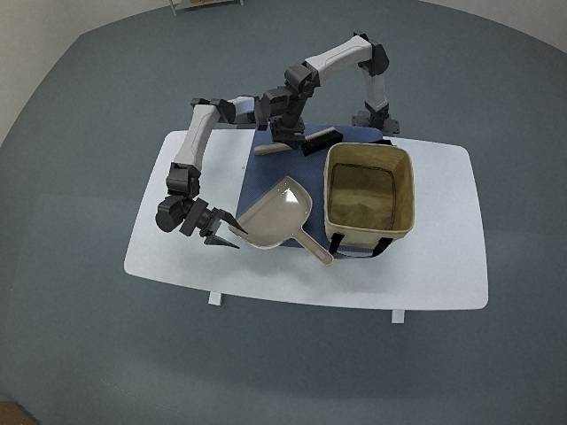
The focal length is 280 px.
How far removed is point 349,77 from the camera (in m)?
2.084

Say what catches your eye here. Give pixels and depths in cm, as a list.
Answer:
- beige fabric basket (371, 190): 80.6 cm
- beige dustpan (281, 222): 79.6 cm
- beige brush (323, 136): 86.5 cm

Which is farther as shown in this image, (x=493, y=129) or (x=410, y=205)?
(x=493, y=129)

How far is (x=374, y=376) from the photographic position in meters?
1.224

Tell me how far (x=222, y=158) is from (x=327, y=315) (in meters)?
0.966

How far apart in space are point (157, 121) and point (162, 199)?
151.4 cm

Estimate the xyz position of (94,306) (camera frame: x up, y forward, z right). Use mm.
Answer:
(-641, 1500, -1286)

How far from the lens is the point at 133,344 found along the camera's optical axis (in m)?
1.389

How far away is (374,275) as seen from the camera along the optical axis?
2.474ft

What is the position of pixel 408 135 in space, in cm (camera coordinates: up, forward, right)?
(55.0, 179.6, 90.0)

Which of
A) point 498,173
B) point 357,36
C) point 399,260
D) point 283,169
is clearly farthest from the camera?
point 498,173

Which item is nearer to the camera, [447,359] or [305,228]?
[305,228]

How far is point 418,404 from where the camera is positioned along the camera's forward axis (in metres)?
1.122

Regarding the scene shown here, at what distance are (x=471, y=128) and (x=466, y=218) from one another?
1.504m

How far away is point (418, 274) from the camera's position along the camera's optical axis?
2.428 feet

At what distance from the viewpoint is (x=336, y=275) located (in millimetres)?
766

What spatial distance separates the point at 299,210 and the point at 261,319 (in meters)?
0.854

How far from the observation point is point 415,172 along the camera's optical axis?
34.41 inches
